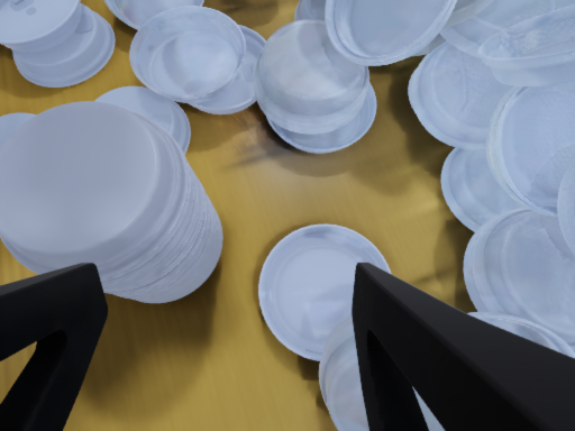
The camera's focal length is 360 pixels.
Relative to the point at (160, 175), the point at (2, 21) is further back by 0.145 m.
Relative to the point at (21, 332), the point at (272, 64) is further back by 0.186 m.
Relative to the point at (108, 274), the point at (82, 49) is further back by 0.137 m.
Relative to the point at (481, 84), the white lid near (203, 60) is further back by 0.038 m.
